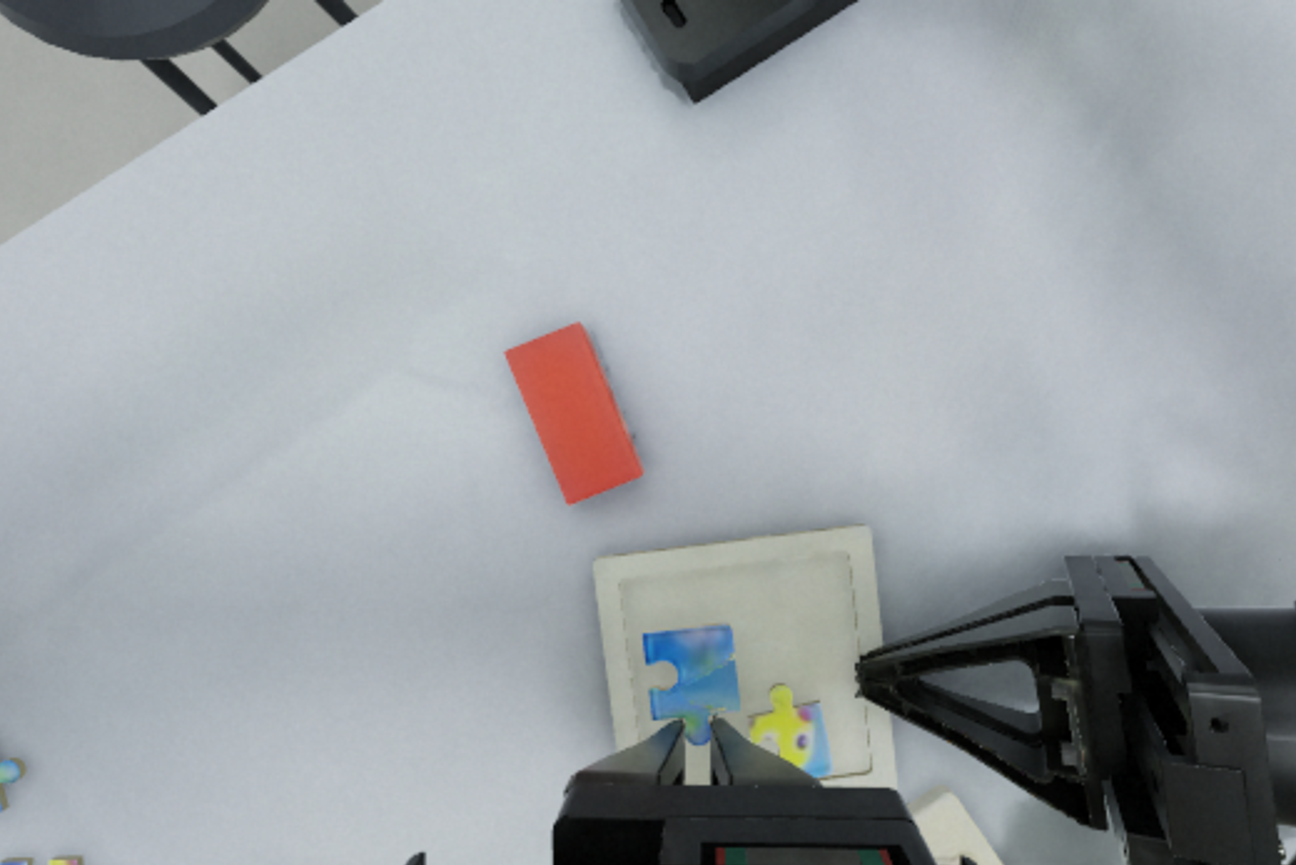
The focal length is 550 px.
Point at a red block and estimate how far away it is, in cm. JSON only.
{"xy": [576, 434], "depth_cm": 19.8}
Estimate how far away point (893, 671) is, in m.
0.207
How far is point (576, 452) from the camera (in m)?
0.199
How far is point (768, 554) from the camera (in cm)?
21.4
